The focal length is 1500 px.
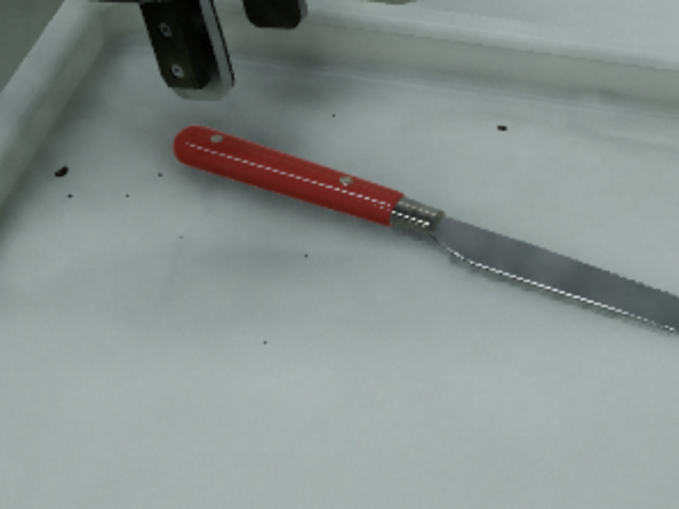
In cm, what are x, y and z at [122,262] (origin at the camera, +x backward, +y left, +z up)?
(-48.9, 7.0, -0.3)

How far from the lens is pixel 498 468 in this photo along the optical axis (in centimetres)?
42.2

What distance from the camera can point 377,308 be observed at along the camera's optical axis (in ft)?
1.556

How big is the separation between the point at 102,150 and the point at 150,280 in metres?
0.076

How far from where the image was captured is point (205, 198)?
0.517m

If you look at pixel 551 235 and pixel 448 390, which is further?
pixel 551 235

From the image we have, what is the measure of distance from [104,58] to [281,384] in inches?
7.52

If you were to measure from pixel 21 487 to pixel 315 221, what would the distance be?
0.145 meters

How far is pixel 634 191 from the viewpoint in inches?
20.75

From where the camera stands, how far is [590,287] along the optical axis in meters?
0.478

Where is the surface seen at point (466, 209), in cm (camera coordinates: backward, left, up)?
(-51.6, -4.4, 1.5)

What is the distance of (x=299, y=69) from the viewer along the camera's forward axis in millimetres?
581

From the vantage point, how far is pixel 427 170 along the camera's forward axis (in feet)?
1.750

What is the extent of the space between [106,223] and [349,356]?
0.338ft

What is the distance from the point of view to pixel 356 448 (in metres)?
0.427
